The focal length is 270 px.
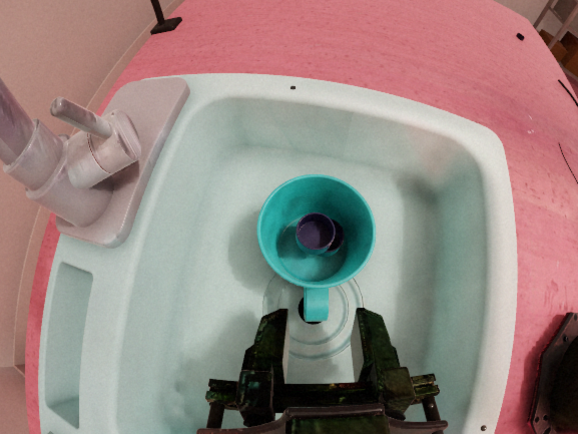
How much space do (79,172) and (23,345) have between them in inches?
57.52

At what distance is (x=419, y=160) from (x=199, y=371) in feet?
0.684

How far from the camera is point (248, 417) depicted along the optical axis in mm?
83

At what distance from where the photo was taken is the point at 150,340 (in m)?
0.132

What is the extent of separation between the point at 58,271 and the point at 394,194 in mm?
238

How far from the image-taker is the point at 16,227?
755 mm

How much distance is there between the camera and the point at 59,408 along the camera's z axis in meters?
0.096

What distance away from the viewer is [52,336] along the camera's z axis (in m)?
0.112

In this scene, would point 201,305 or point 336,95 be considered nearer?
point 336,95

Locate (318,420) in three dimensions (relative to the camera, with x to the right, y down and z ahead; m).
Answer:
(0.007, 0.053, 0.056)

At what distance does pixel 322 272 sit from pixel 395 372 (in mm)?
88

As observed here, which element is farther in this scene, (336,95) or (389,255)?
(389,255)

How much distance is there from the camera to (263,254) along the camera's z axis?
0.431 feet

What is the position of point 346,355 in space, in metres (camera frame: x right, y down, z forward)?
(0.037, 0.089, 0.155)

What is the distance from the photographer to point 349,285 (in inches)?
6.77

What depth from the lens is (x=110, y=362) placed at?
0.335 ft

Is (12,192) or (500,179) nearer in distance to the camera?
(500,179)
